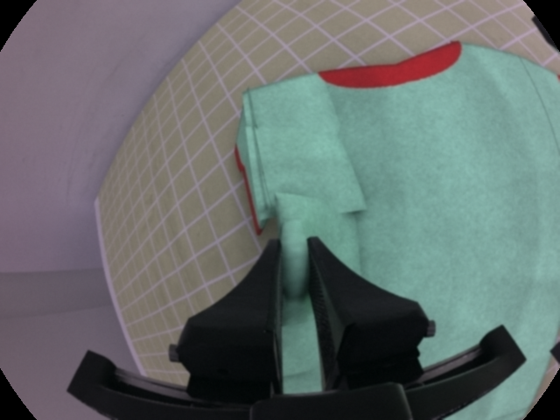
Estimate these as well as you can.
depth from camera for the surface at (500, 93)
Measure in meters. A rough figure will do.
0.10 m

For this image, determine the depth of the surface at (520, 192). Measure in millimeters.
99 mm

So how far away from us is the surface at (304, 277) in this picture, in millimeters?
94 mm

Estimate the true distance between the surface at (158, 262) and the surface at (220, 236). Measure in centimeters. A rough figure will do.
15 cm

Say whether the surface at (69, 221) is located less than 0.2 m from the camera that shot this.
No

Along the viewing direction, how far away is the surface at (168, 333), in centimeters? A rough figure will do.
29 cm

